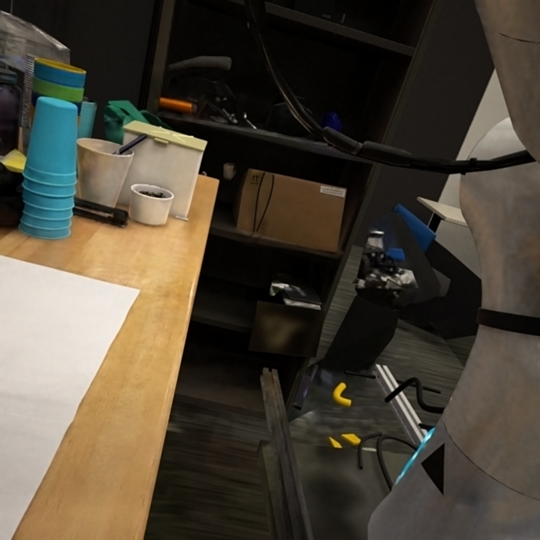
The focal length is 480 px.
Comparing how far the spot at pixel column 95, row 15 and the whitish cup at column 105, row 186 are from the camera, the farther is the spot at pixel column 95, row 15.
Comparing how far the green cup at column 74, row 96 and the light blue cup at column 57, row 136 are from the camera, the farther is the green cup.
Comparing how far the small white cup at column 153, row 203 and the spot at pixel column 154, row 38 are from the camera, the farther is the spot at pixel column 154, row 38.
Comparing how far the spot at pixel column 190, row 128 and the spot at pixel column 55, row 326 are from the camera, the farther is the spot at pixel column 190, row 128.
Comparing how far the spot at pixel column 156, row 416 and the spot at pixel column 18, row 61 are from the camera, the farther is the spot at pixel column 18, row 61.
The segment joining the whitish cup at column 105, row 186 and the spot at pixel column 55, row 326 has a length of 407mm.
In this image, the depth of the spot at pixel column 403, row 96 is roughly 1596mm.
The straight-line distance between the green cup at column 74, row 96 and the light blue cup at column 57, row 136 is 250mm.
